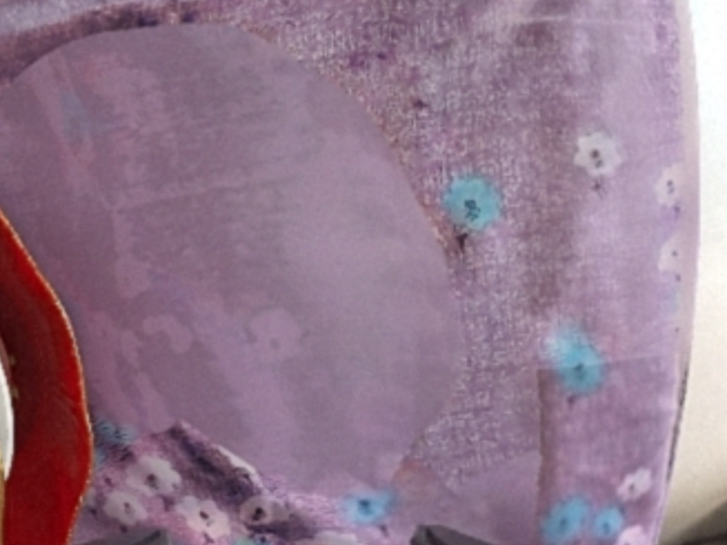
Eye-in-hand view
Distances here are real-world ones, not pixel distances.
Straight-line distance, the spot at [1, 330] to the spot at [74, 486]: 3.3 inches.
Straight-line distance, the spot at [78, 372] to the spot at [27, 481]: 4.0 inches.
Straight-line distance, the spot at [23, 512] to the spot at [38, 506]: 0.5 inches.
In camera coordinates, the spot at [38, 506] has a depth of 9.1 inches.
